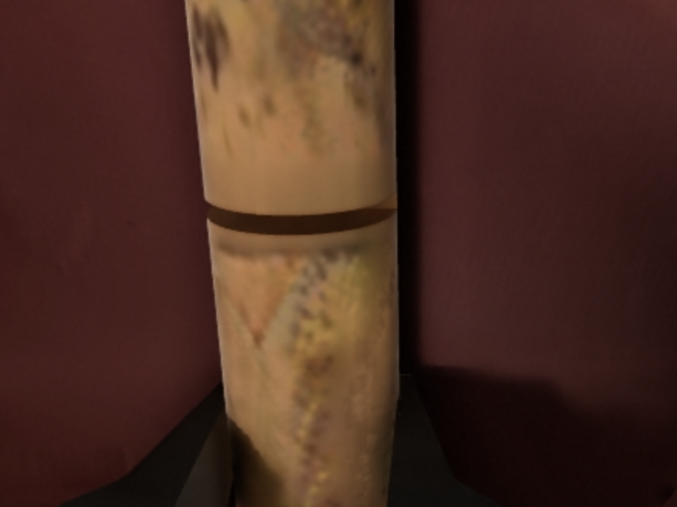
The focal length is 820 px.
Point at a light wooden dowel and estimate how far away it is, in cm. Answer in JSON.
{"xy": [272, 164], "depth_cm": 8.8}
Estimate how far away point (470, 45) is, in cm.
10.6
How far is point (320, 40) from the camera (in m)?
0.085
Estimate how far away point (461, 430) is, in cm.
12.6
